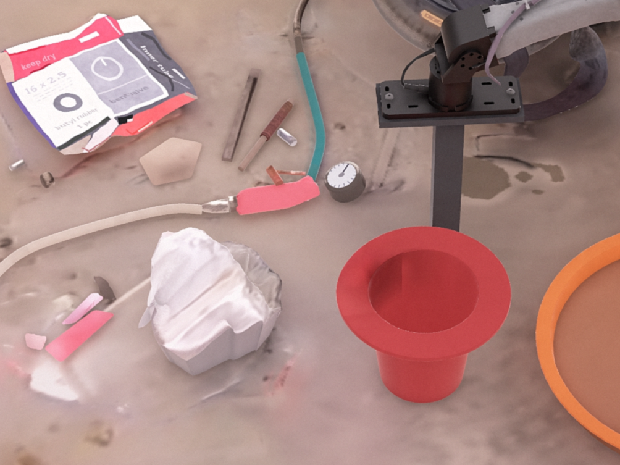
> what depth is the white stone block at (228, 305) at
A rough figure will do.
347 centimetres
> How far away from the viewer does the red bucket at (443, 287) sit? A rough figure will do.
346 centimetres
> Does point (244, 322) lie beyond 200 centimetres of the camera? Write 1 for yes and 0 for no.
1
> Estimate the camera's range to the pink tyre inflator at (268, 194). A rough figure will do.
371 centimetres
